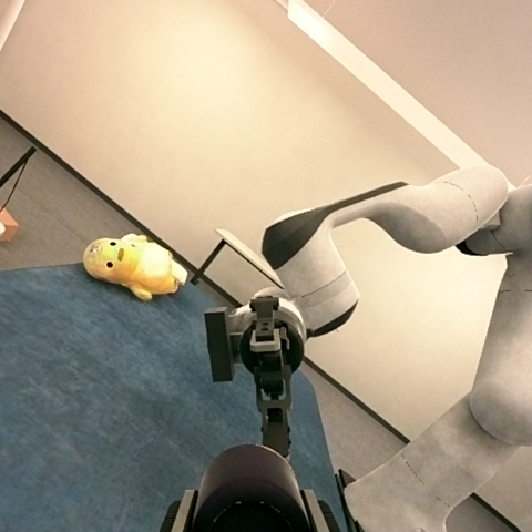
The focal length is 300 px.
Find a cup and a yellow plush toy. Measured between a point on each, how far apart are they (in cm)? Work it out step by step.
Cup: at (234, 523), depth ≈ 14.0 cm
Yellow plush toy: at (154, 275), depth ≈ 66.3 cm
Gap in the image plane ≈ 24.3 cm
Depth gap = 66.3 - 14.0 = 52.3 cm
Total distance = √(gap in the image plane² + depth gap²) = √(24.3² + 52.3²) = 57.7 cm
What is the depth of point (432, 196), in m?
0.458
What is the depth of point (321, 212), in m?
0.430
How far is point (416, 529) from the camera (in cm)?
50.7
